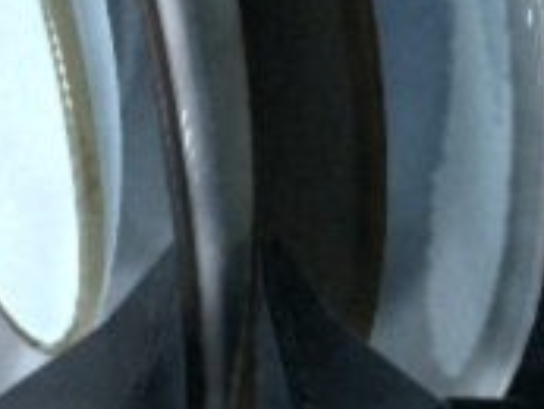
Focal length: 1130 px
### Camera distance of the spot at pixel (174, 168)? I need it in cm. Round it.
approx. 10cm

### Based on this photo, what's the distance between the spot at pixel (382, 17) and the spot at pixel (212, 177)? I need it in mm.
approx. 94mm

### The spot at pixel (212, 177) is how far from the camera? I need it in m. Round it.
approx. 0.10m

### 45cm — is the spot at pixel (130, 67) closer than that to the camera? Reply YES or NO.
YES

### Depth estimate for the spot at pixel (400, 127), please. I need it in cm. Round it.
approx. 20cm

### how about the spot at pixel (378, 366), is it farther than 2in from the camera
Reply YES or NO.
YES

